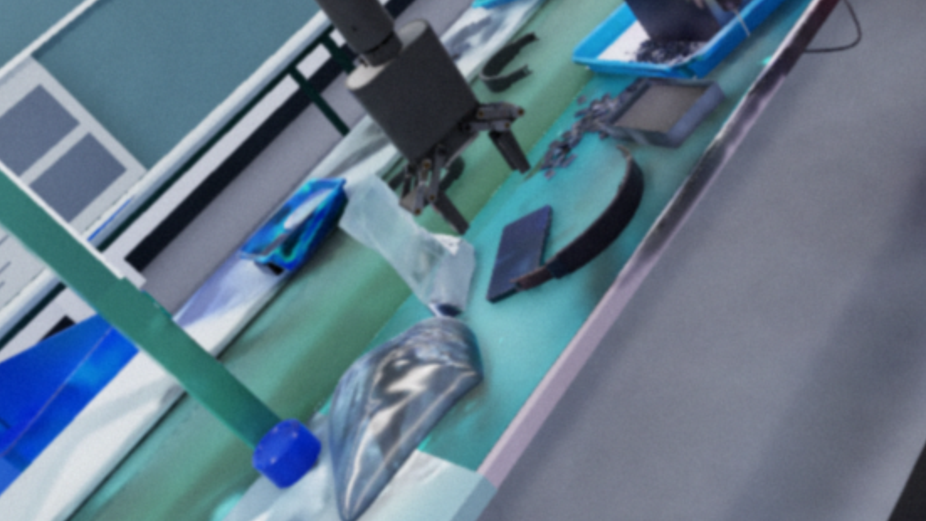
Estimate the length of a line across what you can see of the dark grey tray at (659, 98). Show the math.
Physical span ≈ 11.4 cm
Opposite edges: (633, 142), (696, 78)
Span in the image = √((696 - 633)² + (142 - 78)²) = 90 px
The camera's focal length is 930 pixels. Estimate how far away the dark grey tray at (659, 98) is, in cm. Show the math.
Depth = focal length · physical span / span in the image = 930 · 11.4 / 90 = 117.8 cm
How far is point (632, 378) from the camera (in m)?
2.183
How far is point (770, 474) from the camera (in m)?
1.730
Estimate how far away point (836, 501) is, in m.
1.601
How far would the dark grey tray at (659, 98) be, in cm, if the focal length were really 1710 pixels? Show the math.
Depth = focal length · physical span / span in the image = 1710 · 11.4 / 90 = 216.6 cm
